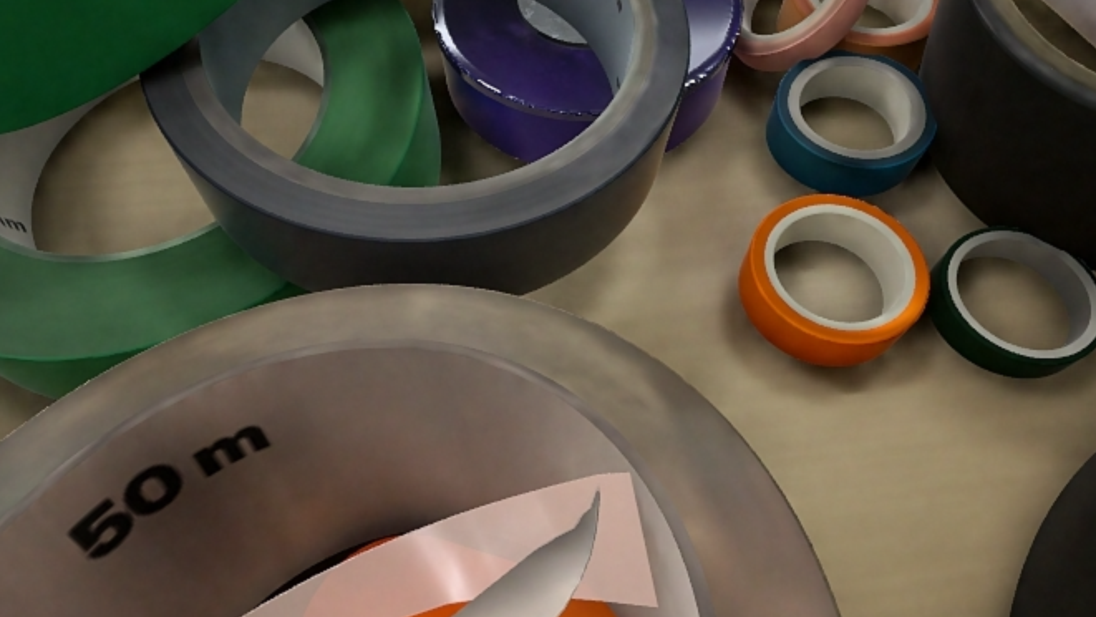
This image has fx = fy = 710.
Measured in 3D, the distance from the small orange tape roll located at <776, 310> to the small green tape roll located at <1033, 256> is 6.0 centimeters.
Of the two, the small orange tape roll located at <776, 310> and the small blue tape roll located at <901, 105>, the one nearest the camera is the small orange tape roll.
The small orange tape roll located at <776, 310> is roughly 3.4 centimeters across.
